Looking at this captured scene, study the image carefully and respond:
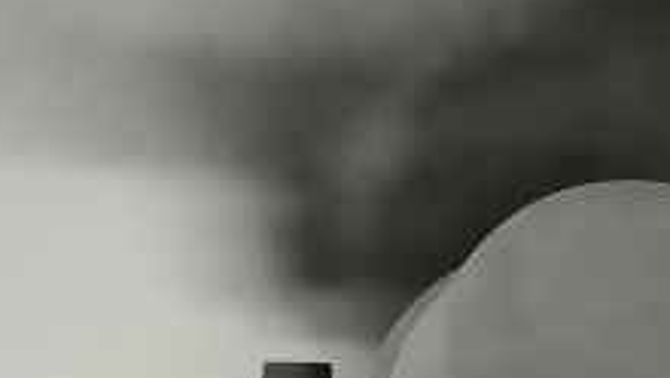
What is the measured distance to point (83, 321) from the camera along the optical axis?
0.570 feet

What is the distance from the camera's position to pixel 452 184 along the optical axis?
14.7 cm

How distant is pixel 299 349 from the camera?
177mm

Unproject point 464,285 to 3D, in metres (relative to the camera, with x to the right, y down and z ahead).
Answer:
(0.009, 0.007, 0.127)

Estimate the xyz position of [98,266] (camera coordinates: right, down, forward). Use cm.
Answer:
(-2.2, 0.7, 16.3)

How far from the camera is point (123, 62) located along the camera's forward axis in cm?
13.3

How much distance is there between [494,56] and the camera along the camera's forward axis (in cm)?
13.0

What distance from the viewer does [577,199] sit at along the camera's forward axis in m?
0.129

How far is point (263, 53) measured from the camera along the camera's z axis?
5.16 inches

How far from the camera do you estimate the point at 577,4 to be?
0.124m

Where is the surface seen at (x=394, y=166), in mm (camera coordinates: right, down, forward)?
(5, -2, 145)

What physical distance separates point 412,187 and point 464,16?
2.5cm

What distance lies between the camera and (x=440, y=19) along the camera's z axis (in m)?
0.126
